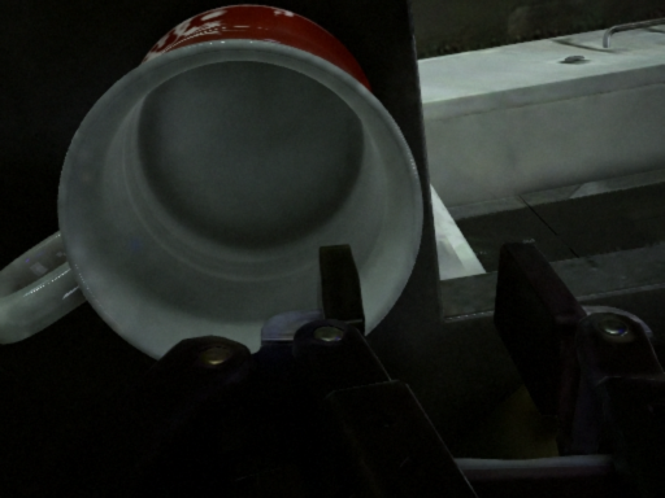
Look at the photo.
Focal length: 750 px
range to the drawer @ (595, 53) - 874 mm
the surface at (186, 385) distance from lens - 111 mm
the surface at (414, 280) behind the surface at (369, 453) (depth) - 213 mm
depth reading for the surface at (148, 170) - 267 mm
